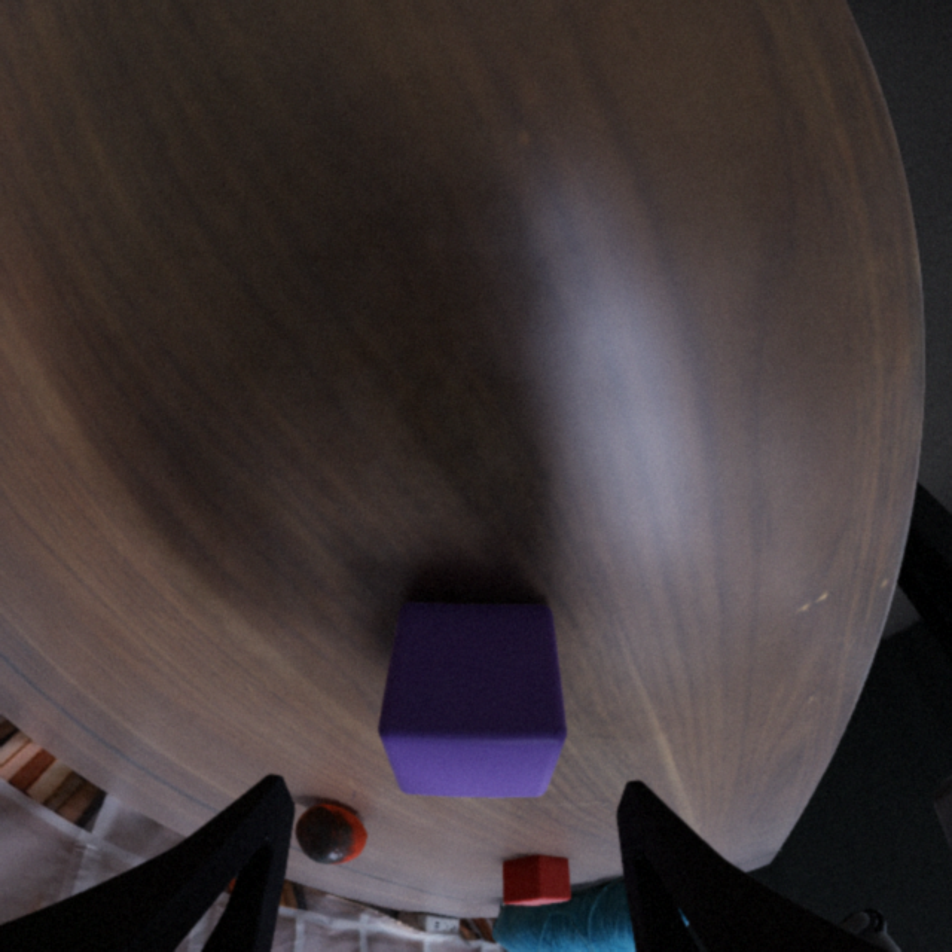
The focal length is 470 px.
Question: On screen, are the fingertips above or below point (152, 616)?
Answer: The fingertips appear below point (152, 616) in the 2D image.

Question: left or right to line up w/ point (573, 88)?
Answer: It's right for point (573, 88).

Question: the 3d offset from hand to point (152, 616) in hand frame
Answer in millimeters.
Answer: To get to point (152, 616): 112 millimetres left, 6 millimetres up and 55 millimetres forward.

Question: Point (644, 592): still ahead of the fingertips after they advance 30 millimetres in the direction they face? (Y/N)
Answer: Y

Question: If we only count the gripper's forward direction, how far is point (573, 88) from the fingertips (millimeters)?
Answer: About 14 millimetres.

